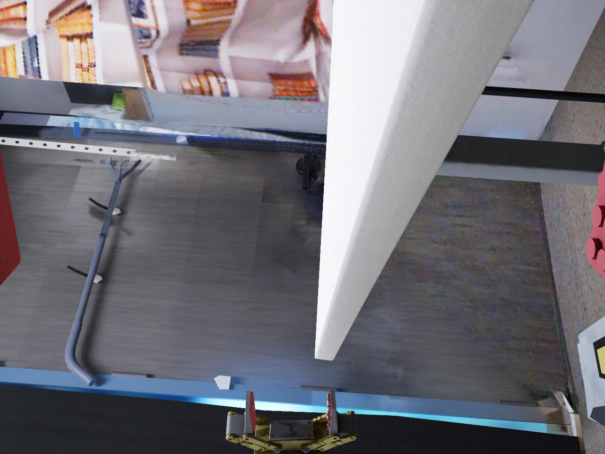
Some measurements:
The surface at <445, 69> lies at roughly fifteen centimetres from the camera.
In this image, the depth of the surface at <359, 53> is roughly thirty centimetres.
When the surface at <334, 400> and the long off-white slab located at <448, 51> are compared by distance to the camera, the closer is the long off-white slab located at <448, 51>.
